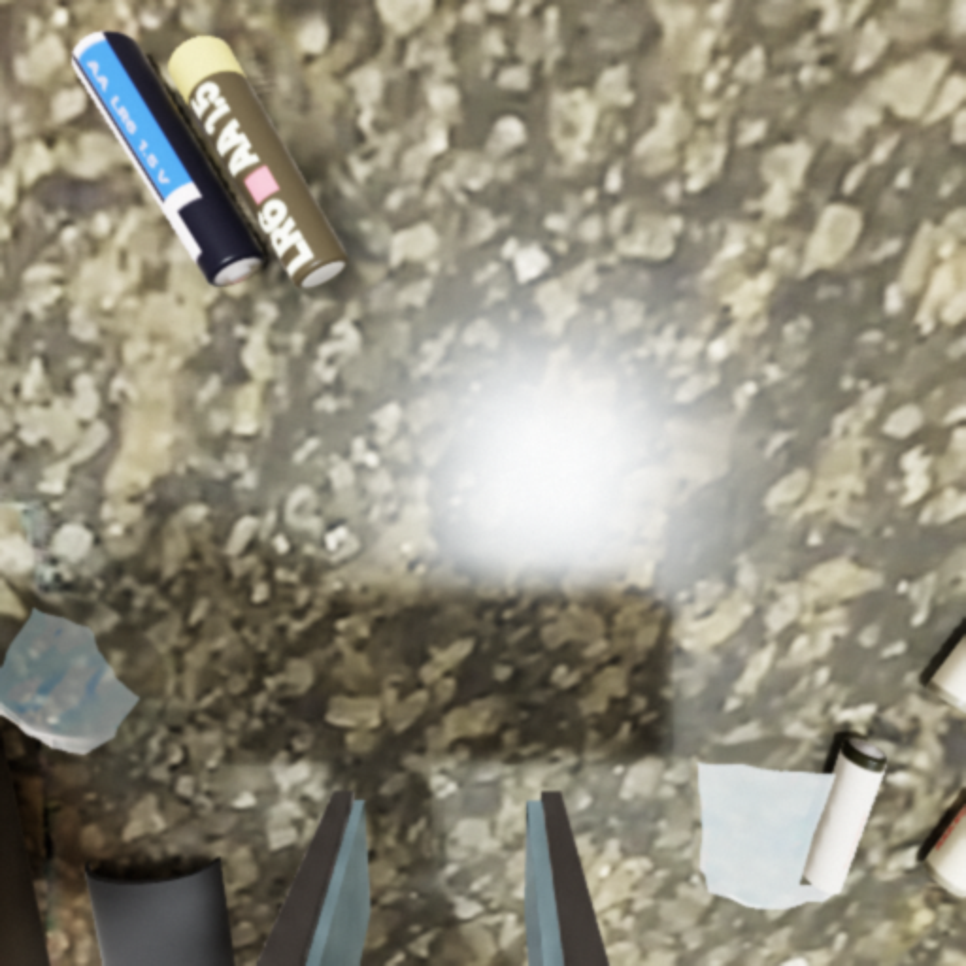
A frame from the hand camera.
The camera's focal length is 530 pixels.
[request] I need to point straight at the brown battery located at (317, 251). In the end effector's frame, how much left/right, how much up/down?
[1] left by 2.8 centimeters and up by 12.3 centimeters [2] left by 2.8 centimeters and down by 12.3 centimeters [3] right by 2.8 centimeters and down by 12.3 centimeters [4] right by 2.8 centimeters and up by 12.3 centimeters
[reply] 1
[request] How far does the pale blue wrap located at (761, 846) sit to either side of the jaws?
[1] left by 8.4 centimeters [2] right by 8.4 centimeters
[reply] 2
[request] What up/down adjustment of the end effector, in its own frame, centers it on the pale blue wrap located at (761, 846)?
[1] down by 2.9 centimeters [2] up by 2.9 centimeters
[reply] 1
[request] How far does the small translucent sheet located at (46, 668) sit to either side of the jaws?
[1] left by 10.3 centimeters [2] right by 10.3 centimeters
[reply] 1
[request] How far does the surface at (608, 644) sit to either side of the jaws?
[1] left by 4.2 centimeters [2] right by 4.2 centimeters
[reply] 2
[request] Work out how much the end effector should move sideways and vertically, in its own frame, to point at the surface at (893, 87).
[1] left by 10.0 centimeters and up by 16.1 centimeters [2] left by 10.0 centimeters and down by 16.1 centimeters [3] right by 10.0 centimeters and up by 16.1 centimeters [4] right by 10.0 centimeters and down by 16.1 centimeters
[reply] 3
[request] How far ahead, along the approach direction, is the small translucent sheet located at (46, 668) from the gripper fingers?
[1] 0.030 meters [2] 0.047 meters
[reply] 1
